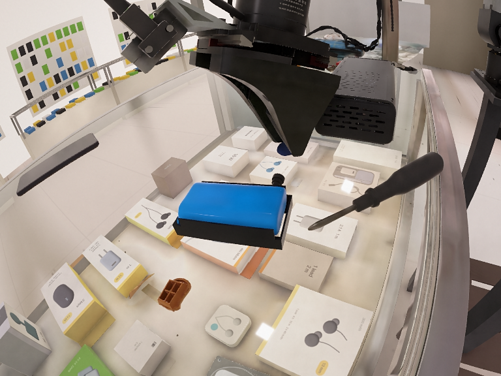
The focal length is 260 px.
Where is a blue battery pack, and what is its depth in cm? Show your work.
Location: (220, 203)
Opposite edges: (183, 198), (290, 213)
Span in pixels = sqrt((290 - 183)^2 + (213 - 198)^2) = 108 px
Physical span: about 7.4 cm
Depth = focal length * physical span / span in pixels = 260 * 7.4 / 108 = 17.8 cm
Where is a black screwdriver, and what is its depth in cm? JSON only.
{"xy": [434, 166], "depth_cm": 16.5}
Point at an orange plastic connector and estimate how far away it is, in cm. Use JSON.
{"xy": [169, 294], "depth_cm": 13.2}
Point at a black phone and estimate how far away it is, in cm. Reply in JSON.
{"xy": [75, 147], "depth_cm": 34.3}
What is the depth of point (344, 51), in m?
0.478
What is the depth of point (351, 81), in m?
0.251
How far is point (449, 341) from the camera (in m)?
0.084
